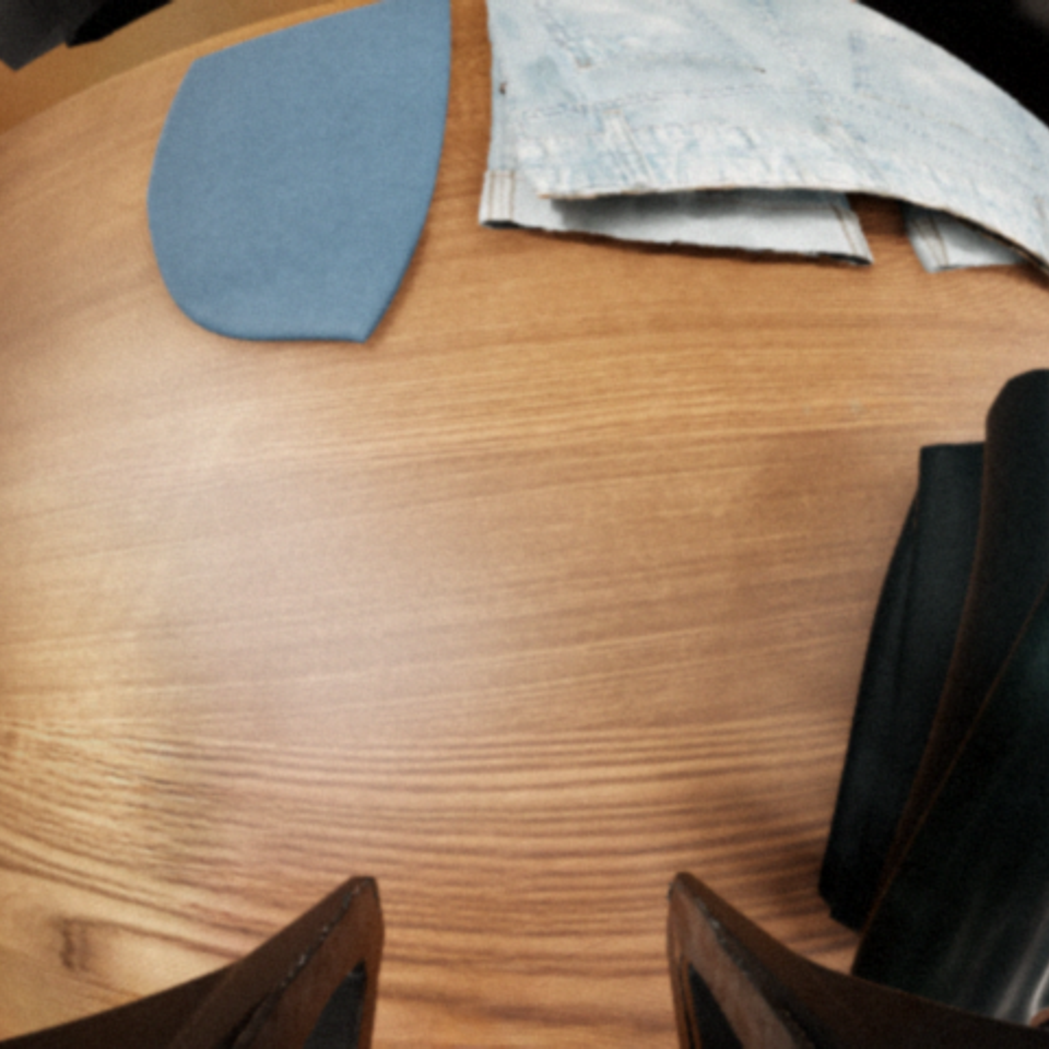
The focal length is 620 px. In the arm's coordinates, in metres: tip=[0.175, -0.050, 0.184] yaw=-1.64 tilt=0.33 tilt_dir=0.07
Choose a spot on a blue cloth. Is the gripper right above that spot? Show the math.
Blue cloth: pixel (328, 119)
Spot straight below the gripper: (544, 749)
Error right in the picture ≈ -0.118 m
Error up in the picture ≈ 0.339 m
Picture right, in the arm's axes = (cos(yaw), sin(yaw)) = (cos(-1.64), sin(-1.64)) = (-0.069, -0.998)
Picture up, in the arm's axes = (-sin(yaw), cos(yaw)) = (0.998, -0.069)
Move = error right * picture right + error up * picture up = -0.118 * (-0.069, -0.998) + 0.339 * (0.998, -0.069) = (0.346, 0.094) m
New position = tip + move = (0.175, -0.050) + (0.346, 0.094) = (0.521, 0.044) m
Distance to move = sqrt(0.346^2 + 0.094^2) = 0.359 m
Lined up (within 0.02 m)? 0.359 >= 0.02, so no
